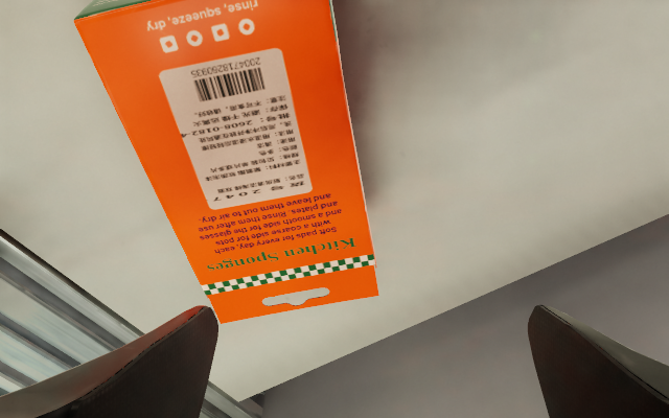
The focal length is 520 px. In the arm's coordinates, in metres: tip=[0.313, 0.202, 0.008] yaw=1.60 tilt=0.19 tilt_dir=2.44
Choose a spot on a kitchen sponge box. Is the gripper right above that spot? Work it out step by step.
Kitchen sponge box: pixel (220, 149)
Spot straight below the gripper: (347, 186)
Gap right in the image: about -0.040 m
Gap up in the image: about 0.019 m
Image right, in the arm's axes = (cos(yaw), sin(yaw)) = (cos(1.60), sin(1.60)) = (-0.029, 1.000)
Image up, in the arm's axes = (-sin(yaw), cos(yaw)) = (-1.000, -0.029)
Move = gap right * image right + gap up * image up = -0.040 * (-0.029, 1.000) + 0.019 * (-1.000, -0.029) = (-0.018, -0.041) m
Target = tip + move = (0.313, 0.202) + (-0.018, -0.041) = (0.295, 0.161) m
Length of the move = sqrt((-0.018)^2 + (-0.041)^2) = 0.045 m
Lined up (within 0.02 m)? 0.045 >= 0.02, so no
